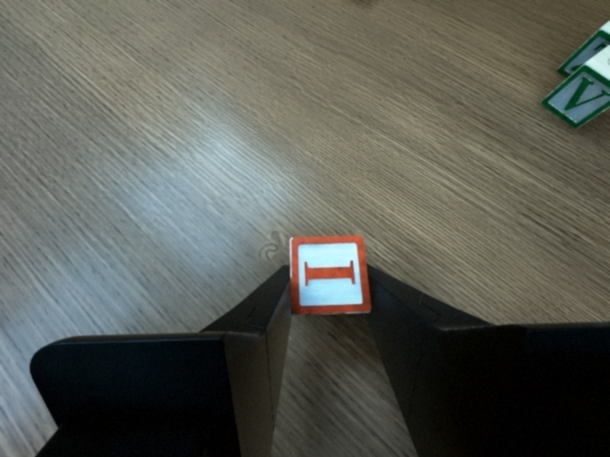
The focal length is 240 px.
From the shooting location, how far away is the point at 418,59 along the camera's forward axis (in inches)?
7.33

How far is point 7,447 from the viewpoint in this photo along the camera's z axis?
0.347 feet

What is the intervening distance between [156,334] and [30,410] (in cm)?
14.5

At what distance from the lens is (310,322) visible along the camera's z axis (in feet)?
0.41

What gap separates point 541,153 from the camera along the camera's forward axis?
0.521ft

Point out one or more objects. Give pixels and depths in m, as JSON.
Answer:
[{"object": "cube", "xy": [323, 276], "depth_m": 0.090}]

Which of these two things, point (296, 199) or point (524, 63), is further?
point (524, 63)

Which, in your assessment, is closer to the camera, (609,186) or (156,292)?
(156,292)

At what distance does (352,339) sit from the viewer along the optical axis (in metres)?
0.12

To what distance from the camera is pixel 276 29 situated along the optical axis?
0.20 meters

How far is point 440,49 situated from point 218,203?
0.682 feet

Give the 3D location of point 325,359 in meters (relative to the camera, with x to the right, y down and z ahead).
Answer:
(0.010, 0.064, 0.118)

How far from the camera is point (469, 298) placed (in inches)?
5.05

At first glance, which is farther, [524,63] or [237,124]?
[524,63]

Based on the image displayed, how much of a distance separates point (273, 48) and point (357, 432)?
251 millimetres

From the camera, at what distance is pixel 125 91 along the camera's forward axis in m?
0.17

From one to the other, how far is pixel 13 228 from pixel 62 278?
4.7 cm

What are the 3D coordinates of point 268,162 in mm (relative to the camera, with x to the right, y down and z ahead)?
(-24, -43, 155)
